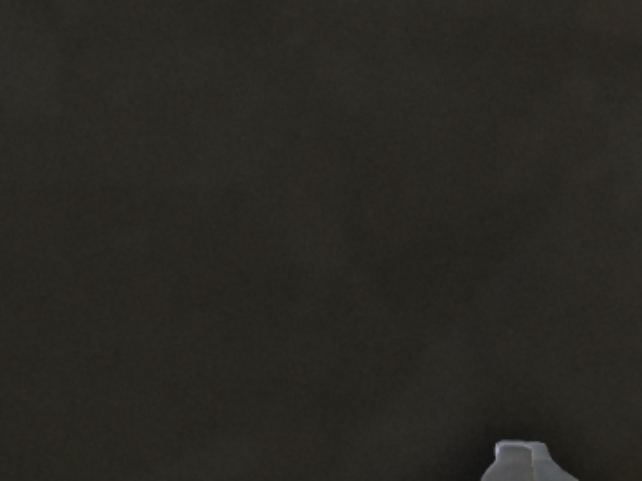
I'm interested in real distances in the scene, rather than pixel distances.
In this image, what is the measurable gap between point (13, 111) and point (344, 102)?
0.123 feet

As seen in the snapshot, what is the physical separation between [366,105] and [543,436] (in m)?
0.059

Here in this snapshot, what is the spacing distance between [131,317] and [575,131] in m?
0.067

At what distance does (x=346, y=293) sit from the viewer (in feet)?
0.289

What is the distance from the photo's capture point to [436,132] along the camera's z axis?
87 mm

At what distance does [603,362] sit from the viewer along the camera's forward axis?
99mm

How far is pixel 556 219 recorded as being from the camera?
9.3cm

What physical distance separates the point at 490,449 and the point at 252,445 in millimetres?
35

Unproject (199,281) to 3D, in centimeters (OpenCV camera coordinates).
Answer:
(-1.4, 0.4, 8.4)

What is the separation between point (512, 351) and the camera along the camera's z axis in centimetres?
9.5

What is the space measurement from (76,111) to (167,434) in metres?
0.040

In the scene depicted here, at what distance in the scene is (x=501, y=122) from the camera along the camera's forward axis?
0.089 metres

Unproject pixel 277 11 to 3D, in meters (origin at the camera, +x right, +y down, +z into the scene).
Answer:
(-0.005, -0.030, 0.080)

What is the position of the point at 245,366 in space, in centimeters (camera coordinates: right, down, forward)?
(-0.9, 1.5, 8.7)

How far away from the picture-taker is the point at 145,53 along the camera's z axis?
0.078 m

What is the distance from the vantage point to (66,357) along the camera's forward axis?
0.271 feet

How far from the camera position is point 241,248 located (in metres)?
0.084
